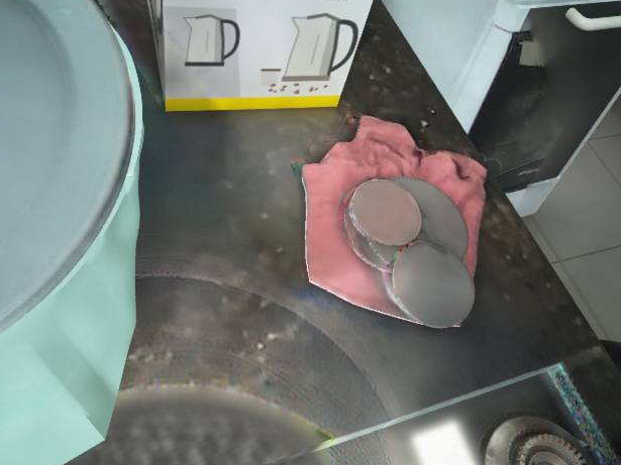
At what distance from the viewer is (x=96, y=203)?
7.04 inches

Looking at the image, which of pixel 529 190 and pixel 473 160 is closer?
pixel 473 160

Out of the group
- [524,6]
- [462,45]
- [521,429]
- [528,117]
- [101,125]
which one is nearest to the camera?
[101,125]

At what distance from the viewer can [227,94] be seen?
451 mm

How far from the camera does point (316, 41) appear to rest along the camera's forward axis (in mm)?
428

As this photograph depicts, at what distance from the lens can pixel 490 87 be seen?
0.970 m

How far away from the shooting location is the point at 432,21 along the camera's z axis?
996mm

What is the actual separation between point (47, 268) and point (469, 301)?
12.05 inches

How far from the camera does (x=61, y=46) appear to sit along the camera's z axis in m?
0.199

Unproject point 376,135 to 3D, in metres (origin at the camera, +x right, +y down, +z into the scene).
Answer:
(0.058, -0.085, 0.471)

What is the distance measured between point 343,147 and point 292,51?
0.087 metres

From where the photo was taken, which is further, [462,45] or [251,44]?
[462,45]

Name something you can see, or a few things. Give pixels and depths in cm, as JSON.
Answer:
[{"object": "pinkish-grey disc", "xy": [396, 223], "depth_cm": 41.2}, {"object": "grey oval disc", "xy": [430, 289], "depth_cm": 39.2}]

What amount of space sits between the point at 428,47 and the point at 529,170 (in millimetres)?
443

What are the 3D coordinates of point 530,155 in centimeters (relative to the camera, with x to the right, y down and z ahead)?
(50.3, -17.5, 122.4)

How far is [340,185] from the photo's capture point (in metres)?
0.429

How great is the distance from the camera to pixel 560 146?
125.4 cm

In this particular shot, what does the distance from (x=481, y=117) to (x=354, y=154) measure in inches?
26.32
